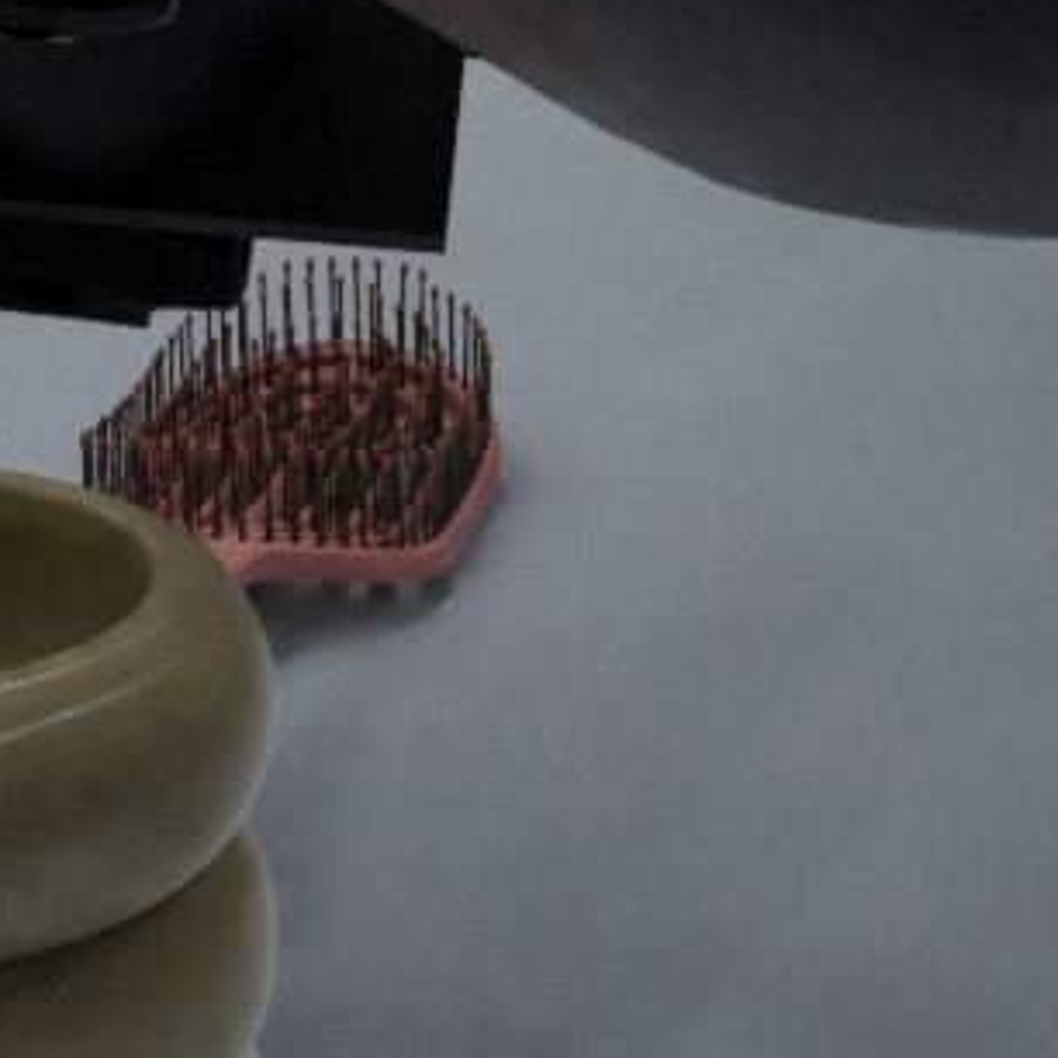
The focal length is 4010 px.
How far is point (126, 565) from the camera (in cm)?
52.2
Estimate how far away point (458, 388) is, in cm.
81.2
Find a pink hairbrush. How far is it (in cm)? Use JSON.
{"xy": [316, 420], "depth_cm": 80.5}
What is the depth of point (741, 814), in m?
0.65
